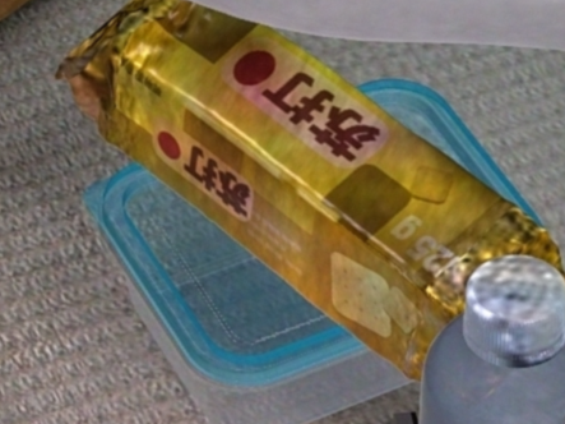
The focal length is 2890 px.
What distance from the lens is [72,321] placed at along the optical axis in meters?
1.092

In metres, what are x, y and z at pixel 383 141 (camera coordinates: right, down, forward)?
(0.035, -0.025, 1.011)

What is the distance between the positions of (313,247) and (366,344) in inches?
1.52

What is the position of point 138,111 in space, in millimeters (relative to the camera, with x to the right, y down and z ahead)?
(-52, -36, 1046)

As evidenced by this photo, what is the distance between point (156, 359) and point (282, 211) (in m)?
0.102

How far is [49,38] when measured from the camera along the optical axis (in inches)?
47.40

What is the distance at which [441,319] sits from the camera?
967 mm

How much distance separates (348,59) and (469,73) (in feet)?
0.166

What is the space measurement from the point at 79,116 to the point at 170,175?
0.430ft

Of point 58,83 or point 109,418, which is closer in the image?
point 109,418

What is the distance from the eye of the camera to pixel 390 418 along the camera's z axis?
106.0 centimetres

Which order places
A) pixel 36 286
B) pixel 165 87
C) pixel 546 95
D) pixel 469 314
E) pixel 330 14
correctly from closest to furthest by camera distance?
pixel 330 14 → pixel 469 314 → pixel 165 87 → pixel 36 286 → pixel 546 95

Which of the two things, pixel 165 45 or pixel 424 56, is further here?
pixel 424 56

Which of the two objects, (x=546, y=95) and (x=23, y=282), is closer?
(x=23, y=282)

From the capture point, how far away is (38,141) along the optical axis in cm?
116.1

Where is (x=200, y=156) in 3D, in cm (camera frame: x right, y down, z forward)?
(-2.9, -2.0, 103.0)

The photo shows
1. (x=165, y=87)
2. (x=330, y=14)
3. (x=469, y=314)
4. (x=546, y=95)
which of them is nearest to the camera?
(x=330, y=14)

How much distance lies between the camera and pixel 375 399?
3.500 feet

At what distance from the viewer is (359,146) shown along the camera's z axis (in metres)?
1.009

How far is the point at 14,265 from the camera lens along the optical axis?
1.112 metres

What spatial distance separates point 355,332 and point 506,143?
0.184m

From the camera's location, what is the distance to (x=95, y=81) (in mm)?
1055
